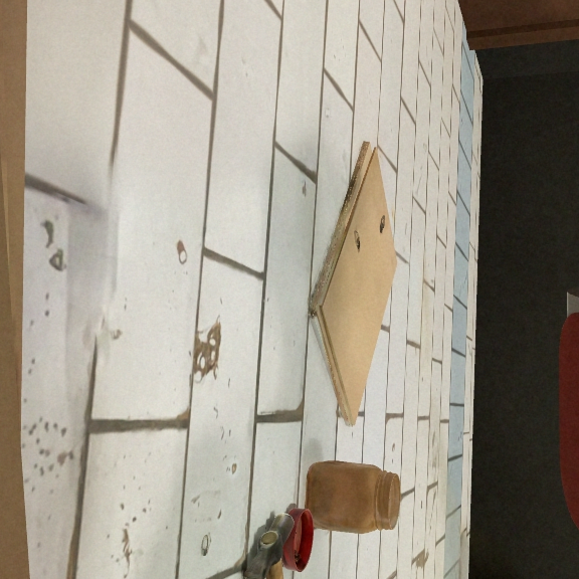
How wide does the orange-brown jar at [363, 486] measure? 0.074 m.
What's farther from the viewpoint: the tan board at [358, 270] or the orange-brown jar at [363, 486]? The tan board.
